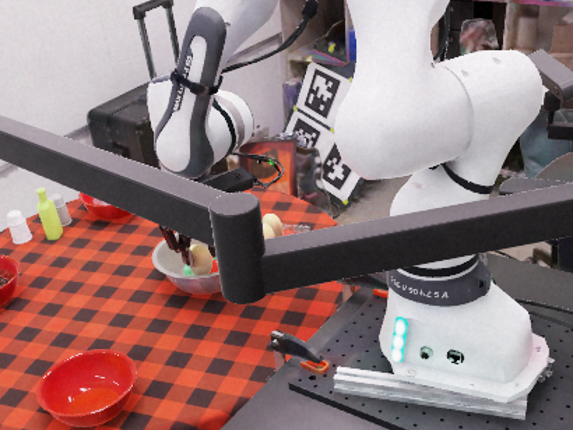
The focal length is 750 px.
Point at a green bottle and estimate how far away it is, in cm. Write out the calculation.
Position in the image: (51, 219)
Edges: (39, 188), (57, 240)
Size in the image = √((57 - 39)² + (240 - 188)²) = 55 px
Real size ≈ 12.4 cm
Depth = focal length · real size / size in the image = 750 · 12.4 / 55 = 169.1 cm
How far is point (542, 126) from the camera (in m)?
2.851
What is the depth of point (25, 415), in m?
1.238
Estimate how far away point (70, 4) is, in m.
2.560
